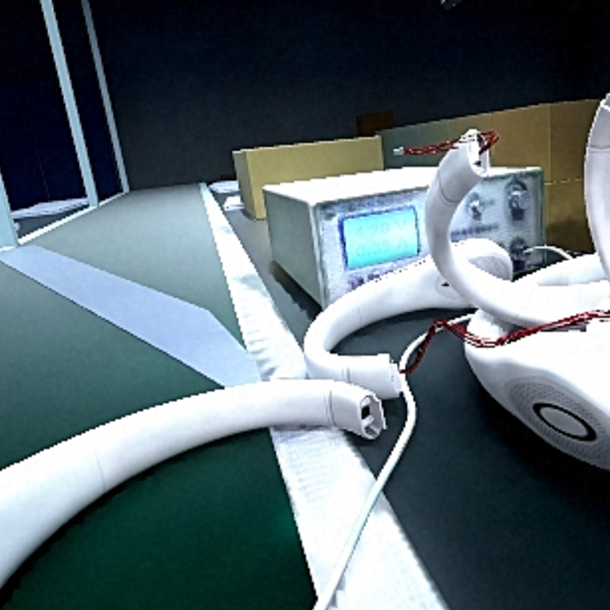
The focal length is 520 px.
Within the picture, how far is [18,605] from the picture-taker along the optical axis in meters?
0.224

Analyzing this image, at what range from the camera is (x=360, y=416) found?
0.279 metres

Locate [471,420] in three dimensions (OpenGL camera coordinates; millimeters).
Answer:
(96, -64, -289)

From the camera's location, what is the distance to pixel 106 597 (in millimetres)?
219

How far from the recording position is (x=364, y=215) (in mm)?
465

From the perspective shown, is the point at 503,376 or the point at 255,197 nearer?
the point at 503,376

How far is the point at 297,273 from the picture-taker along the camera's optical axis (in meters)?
0.594

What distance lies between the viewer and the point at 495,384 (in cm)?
27.2

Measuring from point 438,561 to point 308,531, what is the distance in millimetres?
57

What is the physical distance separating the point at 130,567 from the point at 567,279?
0.341m

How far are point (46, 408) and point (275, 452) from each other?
7.68 inches

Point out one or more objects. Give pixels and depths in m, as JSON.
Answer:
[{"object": "white curved casing", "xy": [511, 295], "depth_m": 0.352}]

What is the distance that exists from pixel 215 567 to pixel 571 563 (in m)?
0.138

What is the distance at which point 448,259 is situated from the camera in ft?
1.012

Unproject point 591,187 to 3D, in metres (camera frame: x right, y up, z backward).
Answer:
(0.182, 0.075, -0.305)

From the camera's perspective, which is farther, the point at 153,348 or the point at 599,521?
the point at 153,348

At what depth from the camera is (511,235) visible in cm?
52.4

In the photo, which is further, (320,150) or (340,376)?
(320,150)
